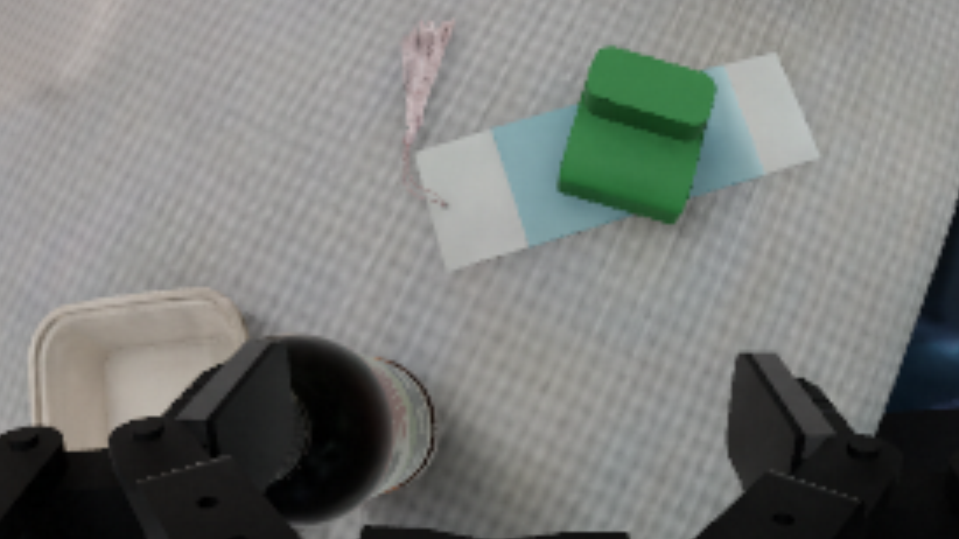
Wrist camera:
Query: i wonder if the green block at [649, 138] is wider than 10 centimeters
Yes or no?
Result: No
Query: What is the depth value of the green block at [649, 138]? Measure in centimetres. Leave out the unit.
Result: 37.8
